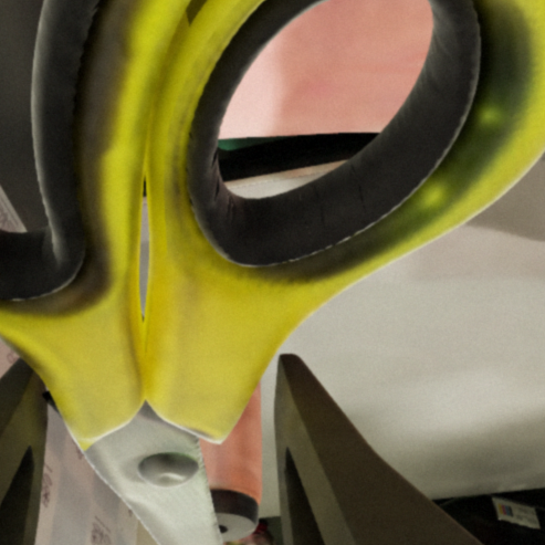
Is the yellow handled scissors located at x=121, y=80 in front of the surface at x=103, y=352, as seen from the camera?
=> Yep.
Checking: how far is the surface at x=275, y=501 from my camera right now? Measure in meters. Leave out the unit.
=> 0.62
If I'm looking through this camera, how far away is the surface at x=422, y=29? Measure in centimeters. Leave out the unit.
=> 27
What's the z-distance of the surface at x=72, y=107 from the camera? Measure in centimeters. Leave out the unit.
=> 8
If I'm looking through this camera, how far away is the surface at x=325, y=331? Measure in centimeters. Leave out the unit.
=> 44
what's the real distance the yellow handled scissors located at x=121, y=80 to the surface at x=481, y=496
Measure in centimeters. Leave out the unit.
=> 64
